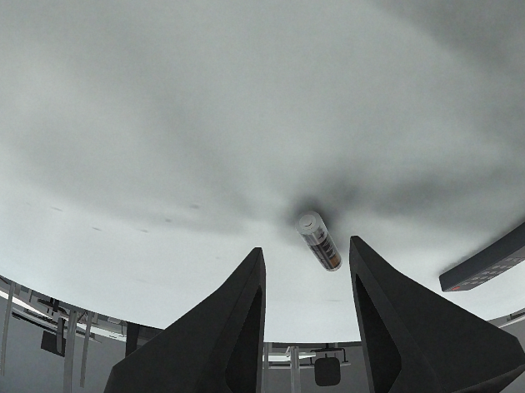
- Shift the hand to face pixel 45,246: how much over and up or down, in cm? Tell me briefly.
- To point right at pixel 45,246, I need to shift 18.5cm left and 3.5cm down.
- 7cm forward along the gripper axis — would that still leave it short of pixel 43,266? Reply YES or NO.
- NO
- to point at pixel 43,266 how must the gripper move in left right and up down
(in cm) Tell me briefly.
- Before approaching pixel 43,266, the arm must first move 24.4cm left and 8.7cm down.
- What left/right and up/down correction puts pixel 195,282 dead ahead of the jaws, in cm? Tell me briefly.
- Lining up the fingers on pixel 195,282 means moving them 7.2cm left and 6.7cm down.
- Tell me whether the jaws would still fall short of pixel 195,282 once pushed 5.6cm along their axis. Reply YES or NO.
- NO
